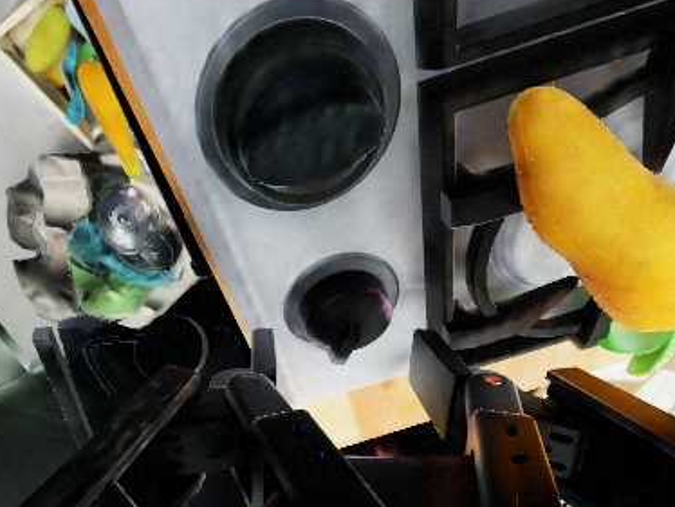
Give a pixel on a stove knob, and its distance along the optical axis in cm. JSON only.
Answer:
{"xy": [363, 300], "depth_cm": 17.5}

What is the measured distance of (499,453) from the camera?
0.088 meters

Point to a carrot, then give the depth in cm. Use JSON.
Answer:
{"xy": [573, 188], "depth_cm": 13.6}

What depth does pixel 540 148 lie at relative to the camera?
5.24 inches

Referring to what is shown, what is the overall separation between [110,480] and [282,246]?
108mm

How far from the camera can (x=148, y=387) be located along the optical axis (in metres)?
0.099

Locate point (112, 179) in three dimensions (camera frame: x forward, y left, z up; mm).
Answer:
(629, 316, 98)

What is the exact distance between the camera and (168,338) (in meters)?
0.747

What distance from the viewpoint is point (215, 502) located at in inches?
24.84

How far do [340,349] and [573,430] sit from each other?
84mm

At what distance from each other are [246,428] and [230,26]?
0.099 m

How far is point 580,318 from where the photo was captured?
220mm

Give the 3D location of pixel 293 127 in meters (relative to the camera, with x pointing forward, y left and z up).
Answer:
(0.121, 0.013, 0.030)

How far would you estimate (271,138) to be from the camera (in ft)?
0.398

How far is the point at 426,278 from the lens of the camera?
197mm

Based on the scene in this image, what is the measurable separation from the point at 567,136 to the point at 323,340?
0.336 feet
